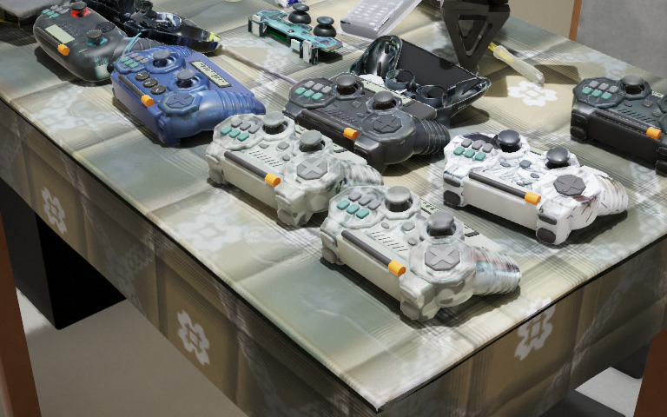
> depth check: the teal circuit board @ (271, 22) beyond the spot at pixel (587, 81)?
yes
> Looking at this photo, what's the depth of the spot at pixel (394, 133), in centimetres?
91.7
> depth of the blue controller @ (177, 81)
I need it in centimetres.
98.9
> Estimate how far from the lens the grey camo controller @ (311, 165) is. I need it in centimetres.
86.0
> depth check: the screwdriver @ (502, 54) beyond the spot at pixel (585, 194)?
yes
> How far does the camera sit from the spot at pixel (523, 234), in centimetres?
85.7
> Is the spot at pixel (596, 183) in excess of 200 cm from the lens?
no
